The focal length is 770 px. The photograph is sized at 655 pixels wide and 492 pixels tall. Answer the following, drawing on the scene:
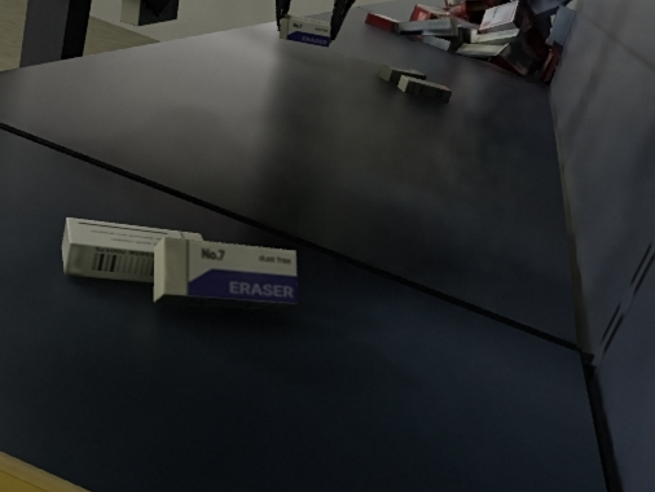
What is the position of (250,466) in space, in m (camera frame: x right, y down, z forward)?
(-0.017, 0.050, 0.174)

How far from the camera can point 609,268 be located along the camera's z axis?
1.045 feet

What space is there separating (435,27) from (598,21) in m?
0.288

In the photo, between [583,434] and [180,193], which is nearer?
[583,434]

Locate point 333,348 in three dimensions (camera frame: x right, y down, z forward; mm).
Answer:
(2, 31, 232)

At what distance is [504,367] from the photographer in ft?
0.834

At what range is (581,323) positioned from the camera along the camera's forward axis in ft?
1.078

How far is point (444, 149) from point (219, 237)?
0.853 feet

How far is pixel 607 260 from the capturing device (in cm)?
32.6

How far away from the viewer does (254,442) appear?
0.182 meters

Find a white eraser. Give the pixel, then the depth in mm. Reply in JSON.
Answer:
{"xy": [250, 280], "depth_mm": 229}

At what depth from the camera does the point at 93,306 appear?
0.707ft

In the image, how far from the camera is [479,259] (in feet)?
1.114

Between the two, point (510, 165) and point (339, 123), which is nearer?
point (339, 123)

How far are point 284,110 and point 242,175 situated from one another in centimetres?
13.6

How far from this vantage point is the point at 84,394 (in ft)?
0.592

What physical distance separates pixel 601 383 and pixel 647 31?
0.258m

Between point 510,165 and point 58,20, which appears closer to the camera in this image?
point 510,165
